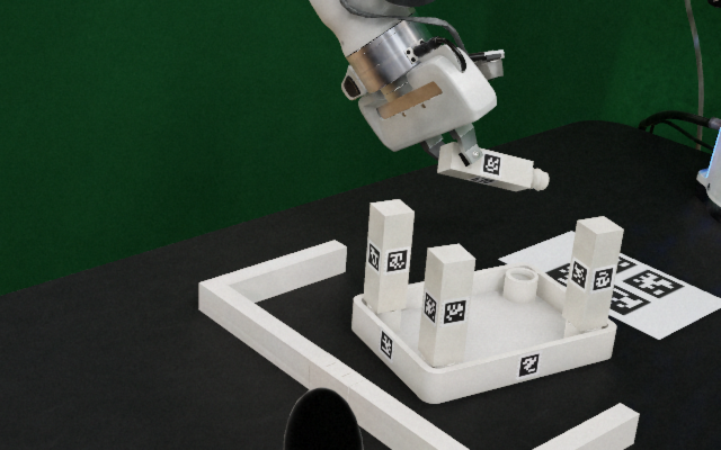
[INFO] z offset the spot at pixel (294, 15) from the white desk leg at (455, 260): 1.21 m
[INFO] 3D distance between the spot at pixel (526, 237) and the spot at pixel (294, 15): 1.00 m
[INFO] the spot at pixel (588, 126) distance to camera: 1.65 m
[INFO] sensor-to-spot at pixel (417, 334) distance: 1.06 m
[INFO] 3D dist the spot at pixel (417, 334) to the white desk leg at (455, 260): 0.15 m
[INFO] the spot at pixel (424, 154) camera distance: 2.34 m
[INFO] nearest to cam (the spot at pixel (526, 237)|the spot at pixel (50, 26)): The spot at pixel (526, 237)
